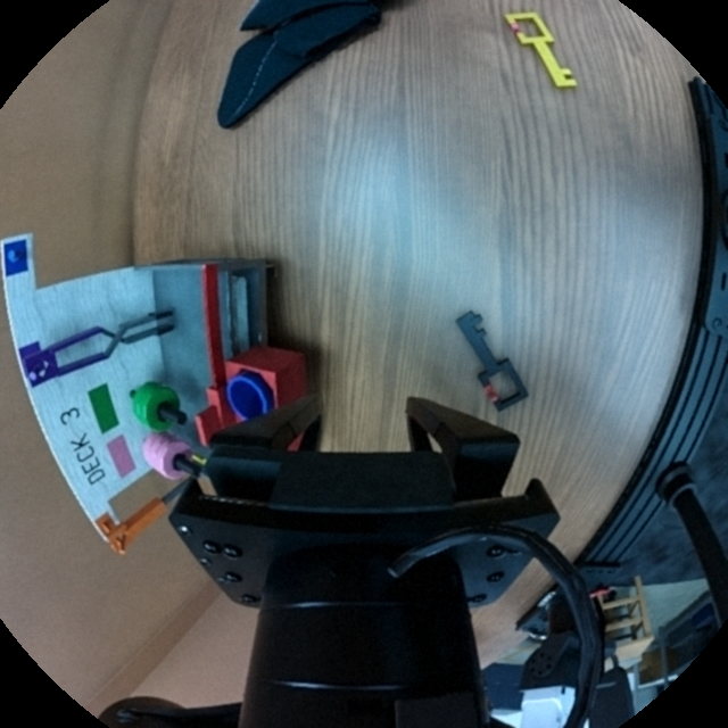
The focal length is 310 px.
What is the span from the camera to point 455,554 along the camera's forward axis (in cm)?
6.4

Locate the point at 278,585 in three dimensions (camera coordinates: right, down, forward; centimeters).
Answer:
(-2.0, 5.1, 5.6)

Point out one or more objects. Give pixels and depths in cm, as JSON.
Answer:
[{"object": "dark clothes", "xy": [250, 69], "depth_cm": 21.4}, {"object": "green double disc", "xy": [172, 396], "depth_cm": 26.2}, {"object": "black key", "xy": [463, 324], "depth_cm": 24.4}, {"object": "yellow key", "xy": [555, 76], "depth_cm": 13.4}]

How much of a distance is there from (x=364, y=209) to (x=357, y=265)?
52 millimetres

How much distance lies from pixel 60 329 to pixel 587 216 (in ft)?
1.521

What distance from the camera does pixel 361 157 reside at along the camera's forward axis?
0.231 metres

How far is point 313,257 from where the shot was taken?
282mm

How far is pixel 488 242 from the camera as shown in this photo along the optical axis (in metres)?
0.220

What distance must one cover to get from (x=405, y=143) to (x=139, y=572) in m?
0.866

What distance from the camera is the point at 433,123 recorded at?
0.198 m

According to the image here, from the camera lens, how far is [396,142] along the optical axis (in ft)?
0.707

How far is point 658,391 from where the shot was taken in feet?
0.634

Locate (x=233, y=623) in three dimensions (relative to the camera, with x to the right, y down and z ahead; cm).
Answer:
(-37.7, 75.2, 60.1)

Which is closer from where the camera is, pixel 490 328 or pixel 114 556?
pixel 490 328

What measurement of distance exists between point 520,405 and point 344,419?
185 millimetres

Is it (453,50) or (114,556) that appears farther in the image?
(114,556)

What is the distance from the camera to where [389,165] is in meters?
0.225

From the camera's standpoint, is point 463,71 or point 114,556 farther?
point 114,556
